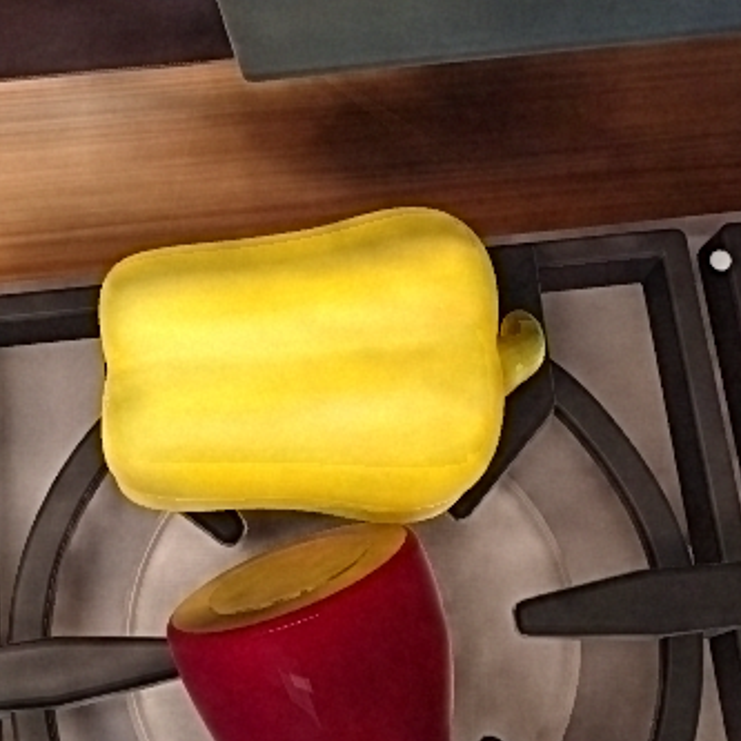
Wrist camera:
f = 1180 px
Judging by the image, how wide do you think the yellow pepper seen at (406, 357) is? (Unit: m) 0.042 m or so.
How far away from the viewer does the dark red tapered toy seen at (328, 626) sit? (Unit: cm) The camera is 15.5 cm from the dark red tapered toy seen at (328, 626).
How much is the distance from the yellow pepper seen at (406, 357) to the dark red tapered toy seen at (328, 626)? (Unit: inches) Somewhere around 1.5 in.
